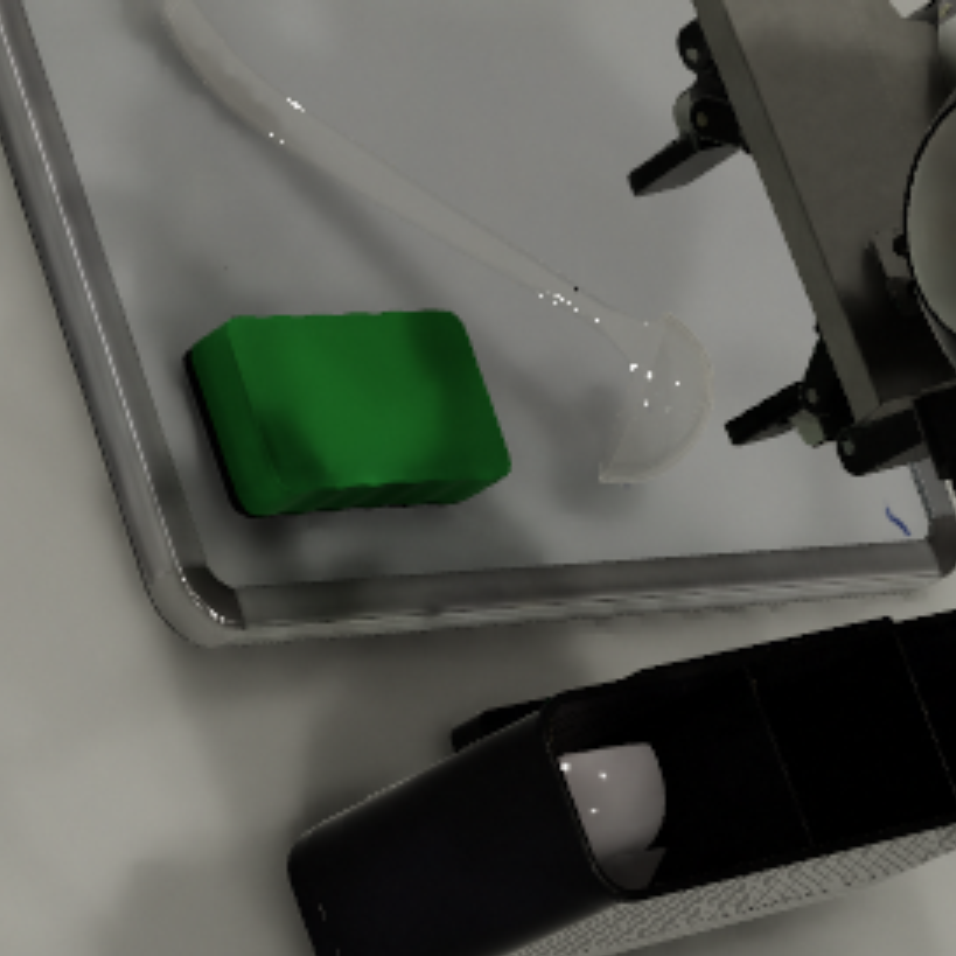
(1) gripper aperture needed for the green eraser located at column 281, row 418? Tell me briefly.
Solution: Around 0.06 m, I'd say.
(2) depth of the black open box located at column 821, row 793
Tell me briefly.
Solution: 2.14 m, roughly.
(3) I'd like to know the distance between the green eraser located at column 281, row 418 and the black open box located at column 821, row 793. Tell me briefly.
Solution: Around 0.20 m.
